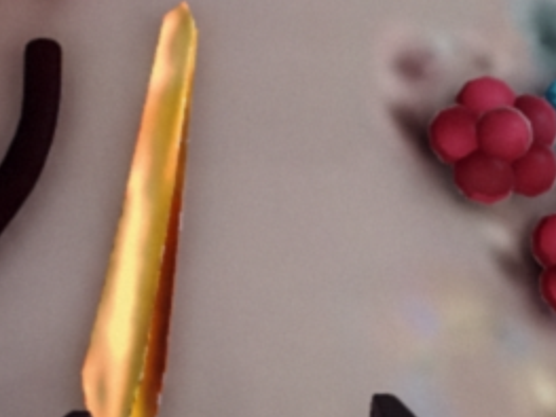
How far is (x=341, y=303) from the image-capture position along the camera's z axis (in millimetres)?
175

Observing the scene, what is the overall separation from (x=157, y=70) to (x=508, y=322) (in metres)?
0.094

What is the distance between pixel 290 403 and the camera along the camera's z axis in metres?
0.169

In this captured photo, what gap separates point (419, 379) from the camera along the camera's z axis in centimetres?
17.1

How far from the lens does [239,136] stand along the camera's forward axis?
184 millimetres

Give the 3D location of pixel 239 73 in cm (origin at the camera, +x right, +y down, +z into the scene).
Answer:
(-0.9, -3.1, 18.8)

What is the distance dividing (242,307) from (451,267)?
46mm

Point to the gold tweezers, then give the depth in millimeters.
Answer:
[117, 348], 166 millimeters

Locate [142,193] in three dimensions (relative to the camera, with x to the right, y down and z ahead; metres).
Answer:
(-0.029, -0.003, 0.175)

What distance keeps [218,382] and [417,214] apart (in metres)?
0.056

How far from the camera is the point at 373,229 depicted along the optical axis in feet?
0.588

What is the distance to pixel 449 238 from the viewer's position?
17.9 centimetres

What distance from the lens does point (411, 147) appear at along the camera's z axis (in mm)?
185

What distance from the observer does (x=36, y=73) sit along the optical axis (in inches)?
7.01

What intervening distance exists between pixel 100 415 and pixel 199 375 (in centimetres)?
2.2
